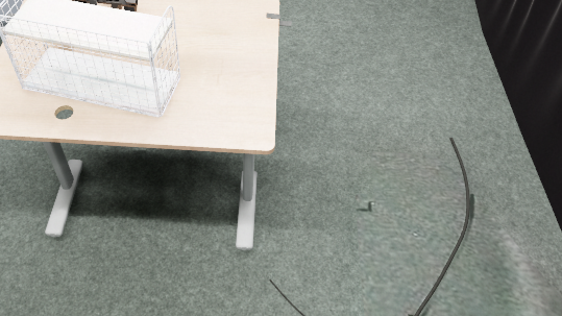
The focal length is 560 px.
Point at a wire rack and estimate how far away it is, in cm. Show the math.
Position in the image: (103, 91)
Edges: (77, 99), (92, 4)
Apparent size = √((92 - 77)² + (99 - 4)²) = 96 px
Physical size ≈ 25.2 cm
Distance = focal length × physical size / apparent size = 560 × 25.2 / 96 = 147.0 cm
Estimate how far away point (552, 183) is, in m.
2.009
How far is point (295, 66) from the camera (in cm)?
249.8
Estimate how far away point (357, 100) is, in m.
2.359
